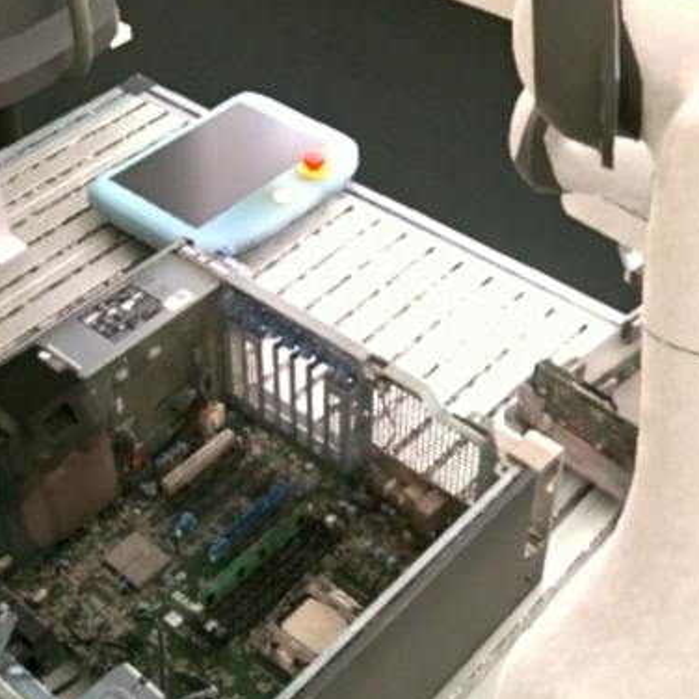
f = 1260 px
The distance from the camera to the expansion card @ (560, 393) is 118.0 centimetres.
Judging by eye, the green ram module @ (240, 573) is 105.8 centimetres from the camera.
Of the surface at (158, 283) and the teach pendant @ (170, 184), the shallower in depth is the surface at (158, 283).
Comparing the surface at (538, 538) and the surface at (144, 688), the smaller distance from the camera belongs to the surface at (144, 688).
Of the surface at (86, 316) and the surface at (603, 281), the one in front from the camera's view is the surface at (86, 316).
The surface at (662, 65) lies at roughly 55.5 centimetres from the camera.
The direct distance between the green ram module @ (240, 573) and the teach pendant @ (170, 184) works out to 56.2 centimetres.
